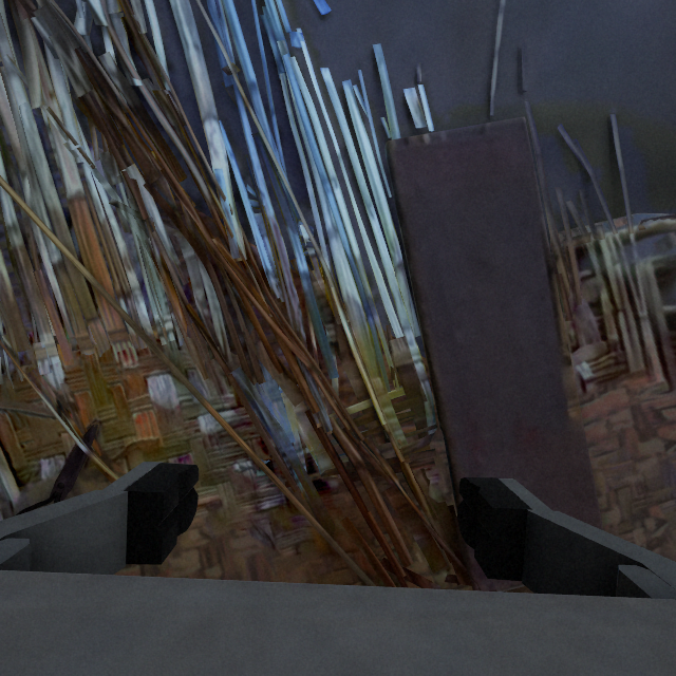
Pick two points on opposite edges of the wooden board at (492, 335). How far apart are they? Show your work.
Real span: about 17.7 cm
Endpoints: (424, 348), (563, 322)
Span in pixels = sqrt((563 - 424)^2 + (348 - 322)^2) = 141 px
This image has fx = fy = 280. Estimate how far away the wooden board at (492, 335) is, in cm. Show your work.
Depth = focal length * real span / span in pixels = 280 * 17.7 / 141 = 35.1 cm
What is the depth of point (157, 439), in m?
0.362
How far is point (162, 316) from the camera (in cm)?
35.6
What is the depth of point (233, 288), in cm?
32.6
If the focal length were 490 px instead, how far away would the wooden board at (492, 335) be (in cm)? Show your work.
Depth = focal length * real span / span in pixels = 490 * 17.7 / 141 = 61.5 cm
